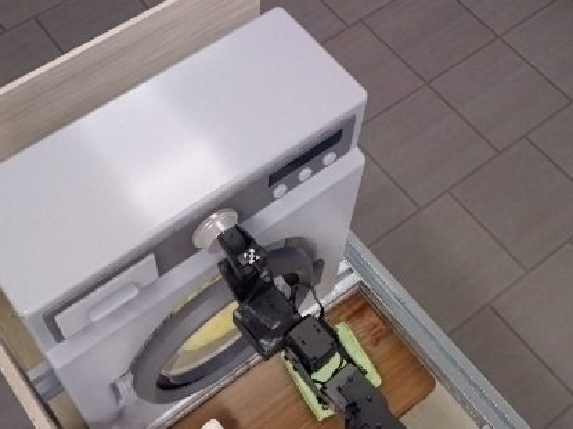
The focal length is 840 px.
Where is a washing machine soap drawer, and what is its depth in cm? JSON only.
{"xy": [74, 320], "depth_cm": 74.3}
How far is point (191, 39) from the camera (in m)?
1.212
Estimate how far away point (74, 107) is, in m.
1.153
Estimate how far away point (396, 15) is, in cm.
264.7
